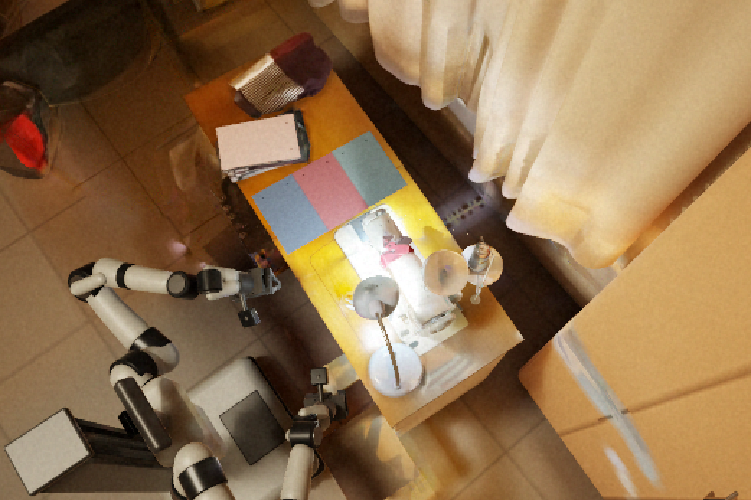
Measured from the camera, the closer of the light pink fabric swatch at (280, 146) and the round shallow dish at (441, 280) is the round shallow dish.
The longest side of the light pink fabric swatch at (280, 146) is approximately 0.7 ft.
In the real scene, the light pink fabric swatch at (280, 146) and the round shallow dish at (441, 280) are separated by 2.2 ft, point to point.
